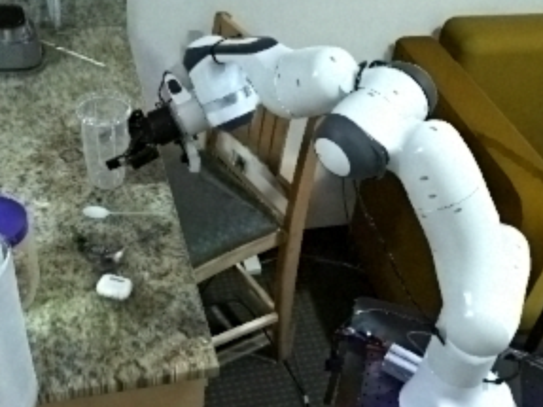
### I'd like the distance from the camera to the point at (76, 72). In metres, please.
1.85

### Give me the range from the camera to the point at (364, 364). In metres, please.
1.54

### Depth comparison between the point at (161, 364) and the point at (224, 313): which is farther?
point at (224, 313)

